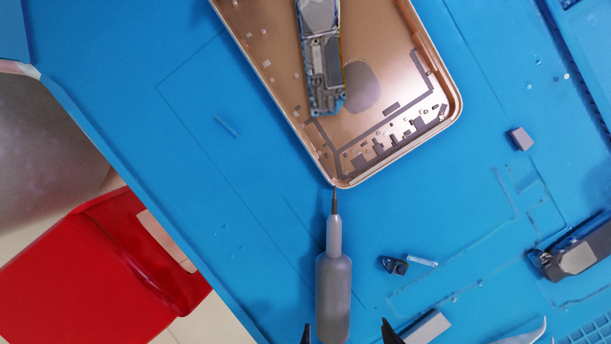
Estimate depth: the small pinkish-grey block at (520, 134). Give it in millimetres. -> ~103 millimetres
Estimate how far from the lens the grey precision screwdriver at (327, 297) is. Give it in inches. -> ~3.8 inches
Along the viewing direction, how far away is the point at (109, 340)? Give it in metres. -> ~0.310 metres
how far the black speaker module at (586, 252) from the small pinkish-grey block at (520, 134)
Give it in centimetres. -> ~7.5 centimetres
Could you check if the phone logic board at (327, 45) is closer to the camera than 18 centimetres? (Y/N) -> Y
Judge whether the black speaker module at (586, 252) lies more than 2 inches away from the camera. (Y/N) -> Y
